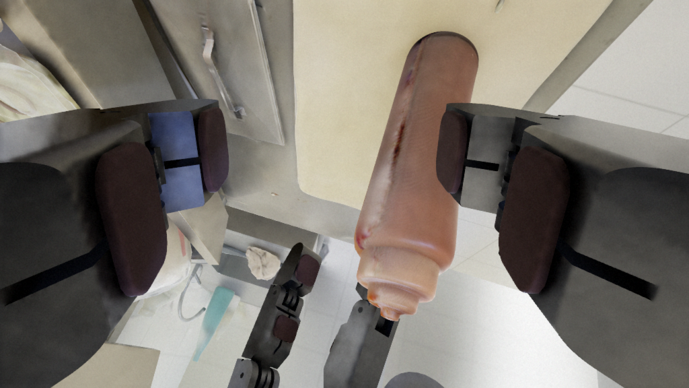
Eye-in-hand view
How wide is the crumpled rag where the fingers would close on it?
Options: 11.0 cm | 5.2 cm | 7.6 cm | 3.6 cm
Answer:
11.0 cm
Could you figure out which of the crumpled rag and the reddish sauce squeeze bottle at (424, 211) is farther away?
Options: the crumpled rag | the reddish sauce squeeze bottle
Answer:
the crumpled rag
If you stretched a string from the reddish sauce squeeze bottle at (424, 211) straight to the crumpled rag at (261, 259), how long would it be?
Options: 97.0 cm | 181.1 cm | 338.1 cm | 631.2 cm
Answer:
97.0 cm
